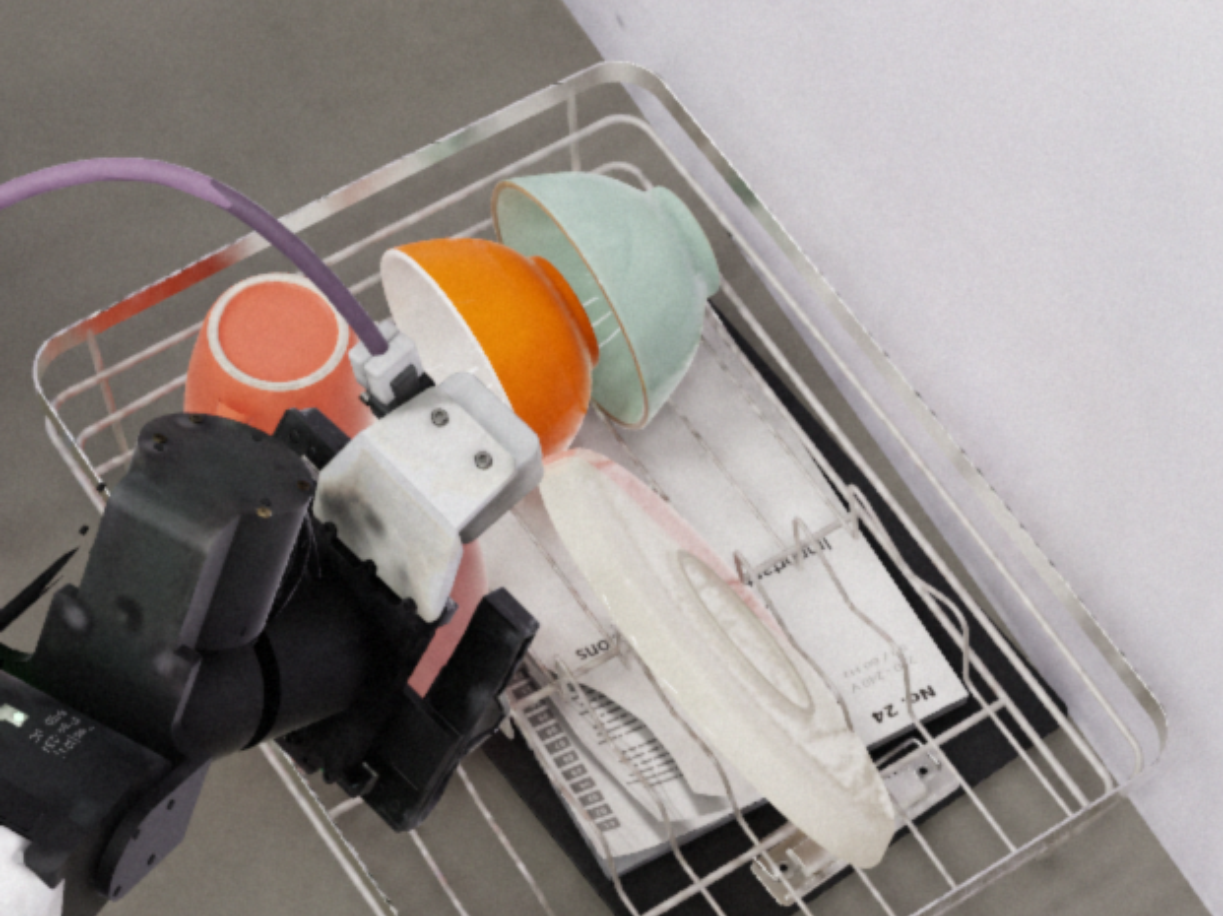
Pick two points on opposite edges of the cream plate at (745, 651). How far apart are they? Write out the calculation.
True size: about 20.1 cm
Opposite edges: (559, 453), (882, 856)
Apparent size = sqrt((882 - 559)^2 + (856 - 453)^2) = 516 px
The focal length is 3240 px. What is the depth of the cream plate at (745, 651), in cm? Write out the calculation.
Depth = focal length * true size / apparent size = 3240 * 20.1 / 516 = 126.2 cm
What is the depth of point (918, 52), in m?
1.275
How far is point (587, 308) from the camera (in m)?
1.459
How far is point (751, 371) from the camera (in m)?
1.458
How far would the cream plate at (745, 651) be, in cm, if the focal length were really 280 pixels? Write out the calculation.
Depth = focal length * true size / apparent size = 280 * 20.1 / 516 = 10.9 cm
